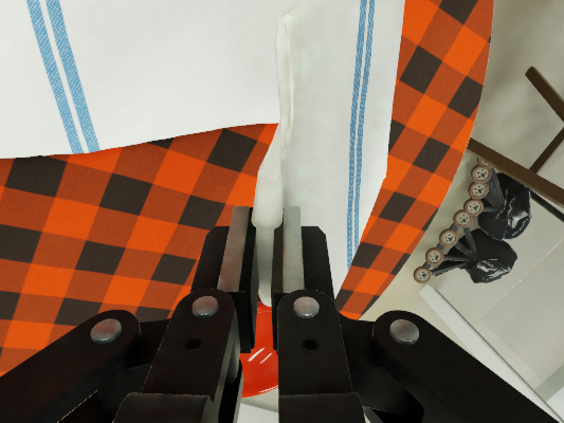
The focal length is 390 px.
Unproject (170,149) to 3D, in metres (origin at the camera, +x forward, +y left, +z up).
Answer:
(0.394, 0.112, 0.062)

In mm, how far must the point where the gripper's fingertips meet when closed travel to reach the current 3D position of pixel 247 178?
316

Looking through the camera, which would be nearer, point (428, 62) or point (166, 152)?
point (166, 152)

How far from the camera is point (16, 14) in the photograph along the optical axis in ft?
0.998

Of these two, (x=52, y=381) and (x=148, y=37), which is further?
(x=148, y=37)

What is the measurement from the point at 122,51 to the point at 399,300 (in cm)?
172.3

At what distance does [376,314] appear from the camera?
1810 millimetres

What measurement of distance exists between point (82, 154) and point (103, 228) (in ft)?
0.273

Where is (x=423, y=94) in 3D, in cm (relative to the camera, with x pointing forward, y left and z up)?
(44.7, -16.5, 13.6)

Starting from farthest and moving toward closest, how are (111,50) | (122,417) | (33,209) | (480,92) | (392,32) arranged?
(480,92) > (33,209) > (111,50) > (392,32) > (122,417)

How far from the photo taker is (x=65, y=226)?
40.1 centimetres

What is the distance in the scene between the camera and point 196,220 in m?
0.441

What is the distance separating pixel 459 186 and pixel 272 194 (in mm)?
1643

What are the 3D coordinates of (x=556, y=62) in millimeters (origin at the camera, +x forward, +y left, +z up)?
(1415, -1018, 552)

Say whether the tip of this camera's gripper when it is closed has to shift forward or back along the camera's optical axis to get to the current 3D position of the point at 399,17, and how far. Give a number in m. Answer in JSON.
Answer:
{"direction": "forward", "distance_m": 0.088}

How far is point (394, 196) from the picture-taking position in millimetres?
508

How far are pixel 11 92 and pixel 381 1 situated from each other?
0.313 metres

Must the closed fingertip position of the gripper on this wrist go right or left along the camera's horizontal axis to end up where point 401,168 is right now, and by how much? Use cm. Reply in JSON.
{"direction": "right", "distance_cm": 15.6}

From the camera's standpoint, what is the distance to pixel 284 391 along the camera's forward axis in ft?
0.209

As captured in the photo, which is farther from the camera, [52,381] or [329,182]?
[329,182]

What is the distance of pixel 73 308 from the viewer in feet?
1.474

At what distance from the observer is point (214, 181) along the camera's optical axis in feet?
1.390

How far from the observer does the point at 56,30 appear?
316 mm

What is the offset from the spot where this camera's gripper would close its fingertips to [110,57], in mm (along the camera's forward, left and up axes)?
(213, 143, 139)

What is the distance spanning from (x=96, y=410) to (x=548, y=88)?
1624 mm

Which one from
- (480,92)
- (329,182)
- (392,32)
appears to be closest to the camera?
(329,182)

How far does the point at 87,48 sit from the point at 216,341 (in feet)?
1.105
